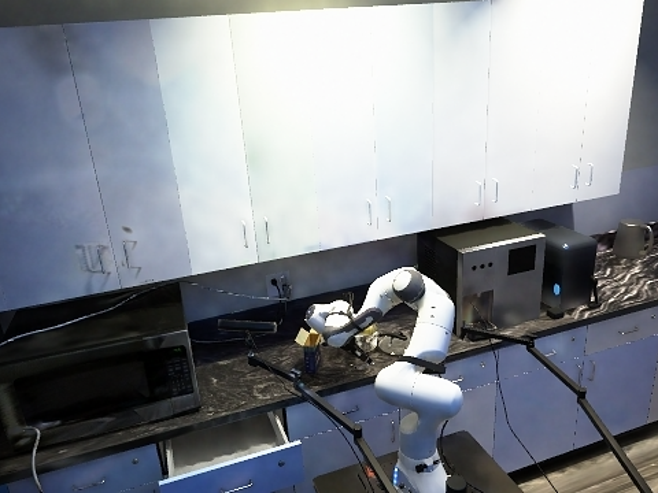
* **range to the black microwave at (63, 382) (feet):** 5.8
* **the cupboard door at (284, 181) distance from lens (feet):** 6.7
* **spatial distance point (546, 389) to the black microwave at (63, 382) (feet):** 6.8
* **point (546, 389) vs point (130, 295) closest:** point (130, 295)
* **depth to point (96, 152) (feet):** 5.8
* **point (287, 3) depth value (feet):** 7.1
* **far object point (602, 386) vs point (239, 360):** point (602, 386)
